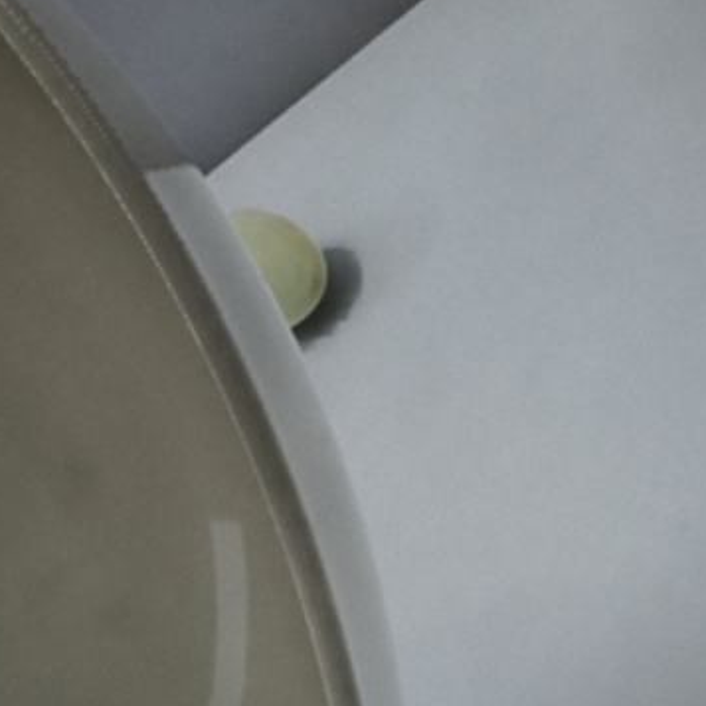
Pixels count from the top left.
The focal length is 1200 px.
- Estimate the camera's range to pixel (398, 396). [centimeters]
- 38.3 centimeters.
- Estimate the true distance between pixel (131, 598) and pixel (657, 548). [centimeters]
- 17.8 centimeters.
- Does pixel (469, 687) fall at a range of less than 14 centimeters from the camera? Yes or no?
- No.
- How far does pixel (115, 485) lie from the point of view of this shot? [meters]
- 0.123 meters.
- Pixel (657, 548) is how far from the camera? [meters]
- 0.274 meters.
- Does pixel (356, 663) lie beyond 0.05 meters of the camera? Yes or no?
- Yes.
